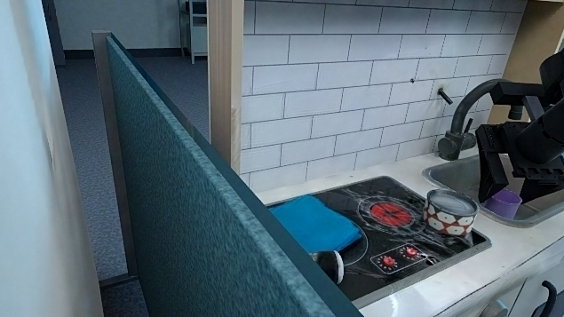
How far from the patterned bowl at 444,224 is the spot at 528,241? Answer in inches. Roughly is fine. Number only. 5
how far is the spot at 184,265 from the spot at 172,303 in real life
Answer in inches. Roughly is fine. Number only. 7
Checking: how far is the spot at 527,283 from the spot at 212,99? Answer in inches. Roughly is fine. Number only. 18
